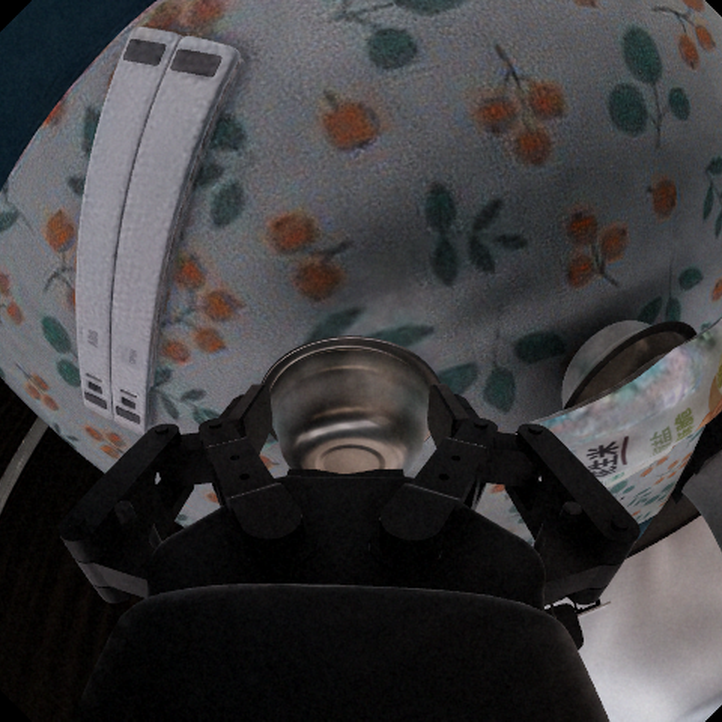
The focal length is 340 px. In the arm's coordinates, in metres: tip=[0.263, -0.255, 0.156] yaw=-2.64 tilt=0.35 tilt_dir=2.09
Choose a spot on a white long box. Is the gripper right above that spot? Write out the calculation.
White long box: pixel (115, 254)
Going straight down, the gripper lands at: (350, 334)
Error right in the picture: about -0.128 m
Error up in the picture: about 0.064 m
Picture right, in the arm's axes = (cos(yaw), sin(yaw)) = (cos(-2.64), sin(-2.64)) = (-0.877, -0.481)
Picture up, in the arm's axes = (-sin(yaw), cos(yaw)) = (0.481, -0.877)
Move = error right * picture right + error up * picture up = -0.128 * (-0.877, -0.481) + 0.064 * (0.481, -0.877) = (0.143, 0.005) m
New position = tip + move = (0.263, -0.255) + (0.143, 0.005) = (0.406, -0.250) m
Length of the move = sqrt(0.143^2 + 0.005^2) = 0.143 m
Lined up (within 0.02 m)? 0.143 >= 0.02, so no
